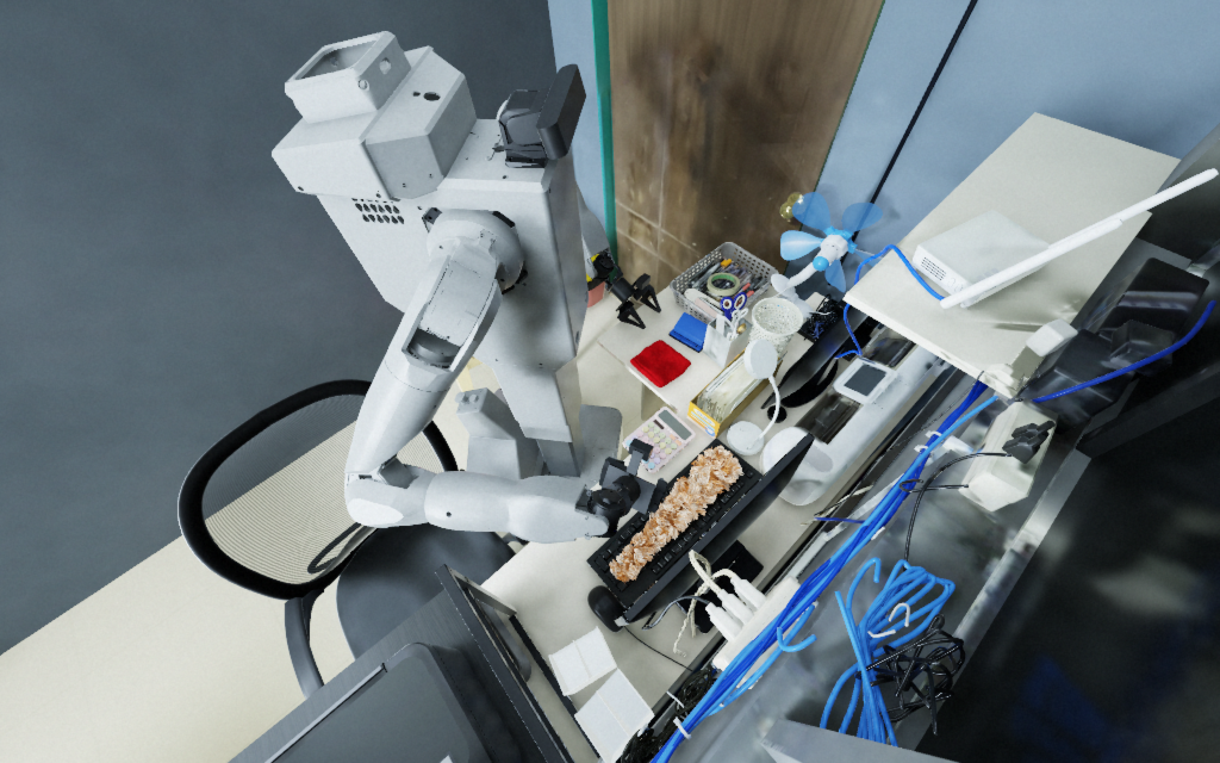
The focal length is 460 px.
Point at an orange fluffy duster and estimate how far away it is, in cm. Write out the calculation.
Position in the image: (679, 507)
Edges: (616, 578), (731, 453)
Apparent size = sqrt((731 - 616)**2 + (578 - 453)**2) = 170 px
True size ~ 39.5 cm
Depth = focal length * true size / apparent size = 460 * 39.5 / 170 = 106.9 cm
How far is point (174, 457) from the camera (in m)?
1.694
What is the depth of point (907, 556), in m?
0.469
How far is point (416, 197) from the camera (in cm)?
68.6
